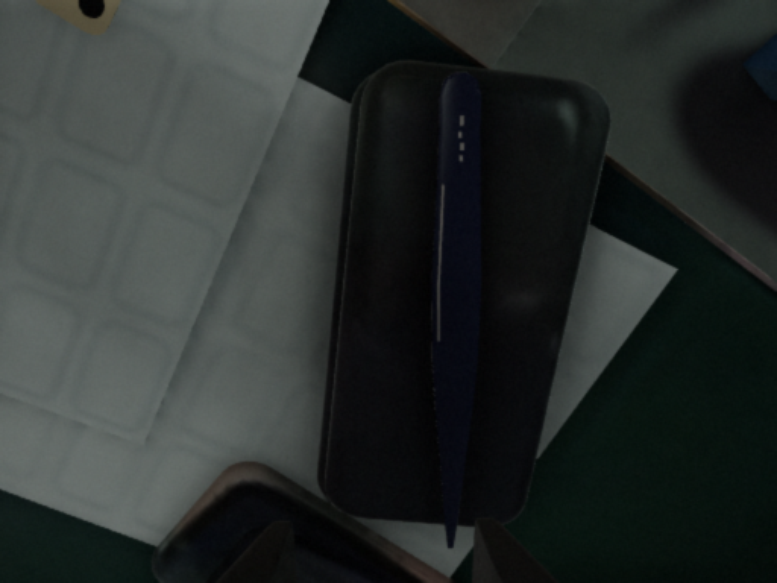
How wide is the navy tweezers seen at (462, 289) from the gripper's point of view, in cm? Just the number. 1.1
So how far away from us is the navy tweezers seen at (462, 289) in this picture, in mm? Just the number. 173
